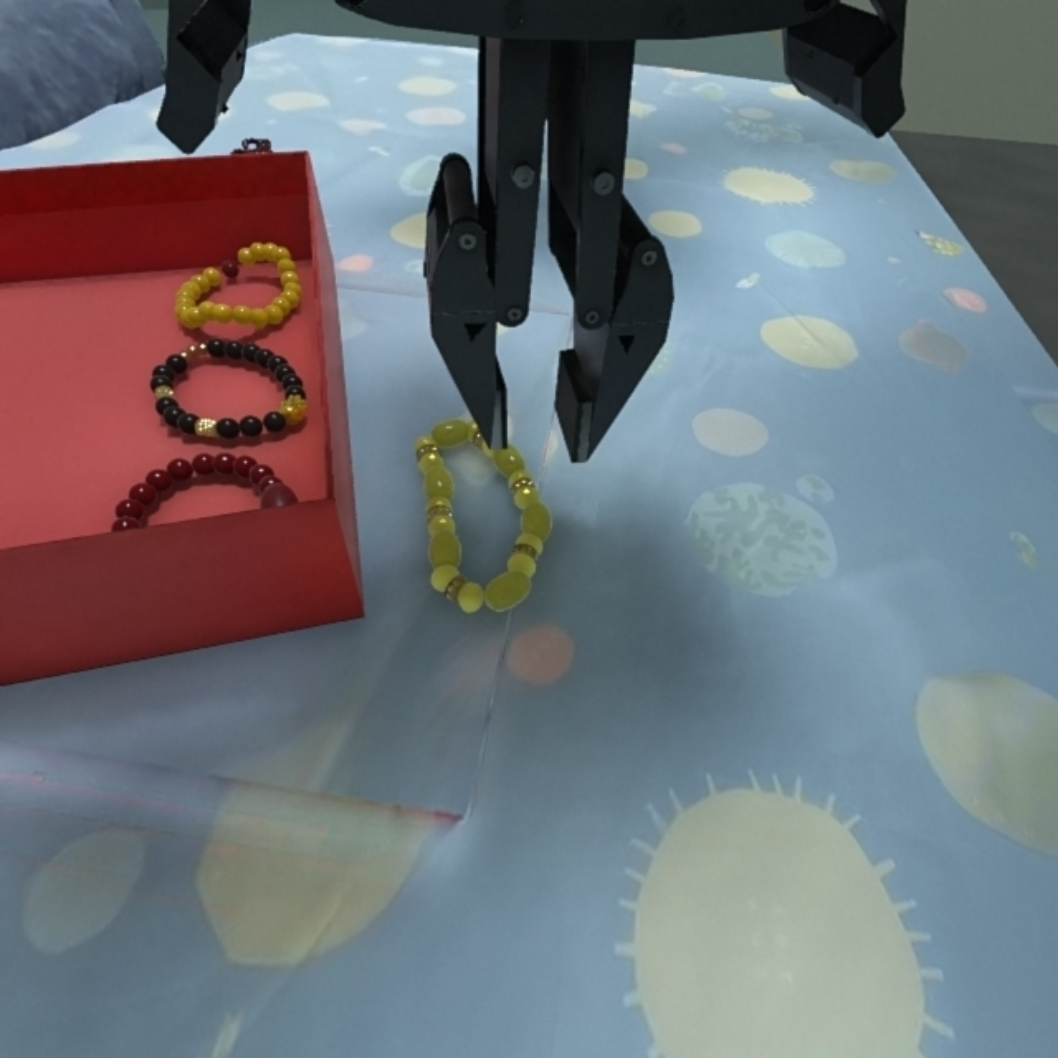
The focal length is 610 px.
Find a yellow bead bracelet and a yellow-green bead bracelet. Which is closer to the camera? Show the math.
Yellow bead bracelet: pixel (189, 306), depth ≈ 27.7 cm
Yellow-green bead bracelet: pixel (468, 597), depth ≈ 18.0 cm
Comparison: 18.0 < 27.7
Closer to the camera: yellow-green bead bracelet
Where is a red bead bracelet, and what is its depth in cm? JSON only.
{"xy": [271, 493], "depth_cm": 19.6}
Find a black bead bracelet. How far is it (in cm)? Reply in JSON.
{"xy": [293, 397], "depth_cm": 23.6}
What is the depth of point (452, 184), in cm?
13.1
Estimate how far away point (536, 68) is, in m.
0.100
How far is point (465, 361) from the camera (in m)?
0.141
